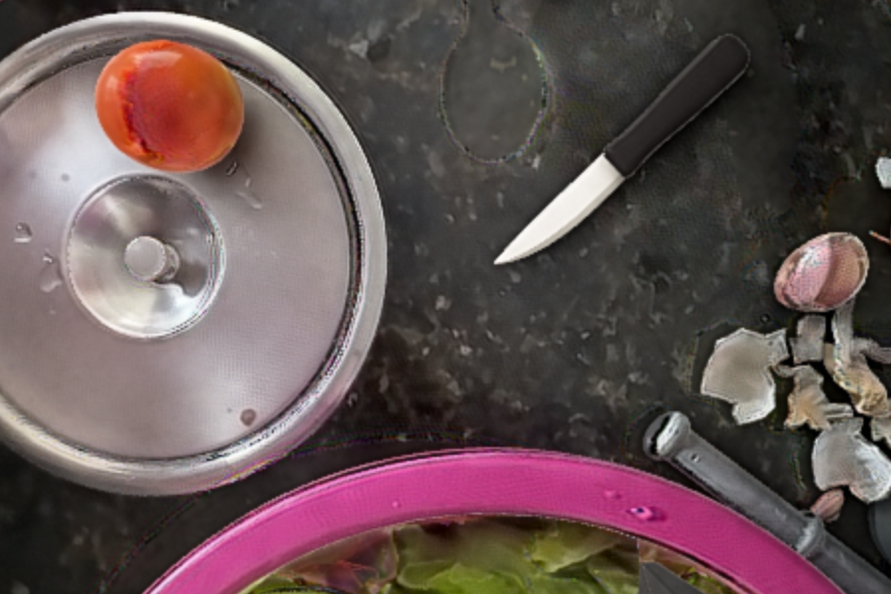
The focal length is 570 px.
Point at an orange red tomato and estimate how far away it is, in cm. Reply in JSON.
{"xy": [183, 122], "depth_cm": 21.5}
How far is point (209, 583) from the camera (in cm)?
17.7
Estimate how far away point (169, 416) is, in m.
0.26
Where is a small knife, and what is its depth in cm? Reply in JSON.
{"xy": [536, 237], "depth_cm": 25.4}
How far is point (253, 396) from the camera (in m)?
0.26
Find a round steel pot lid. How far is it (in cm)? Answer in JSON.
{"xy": [141, 326], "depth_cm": 27.1}
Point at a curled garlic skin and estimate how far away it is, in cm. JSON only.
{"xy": [864, 469], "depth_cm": 25.4}
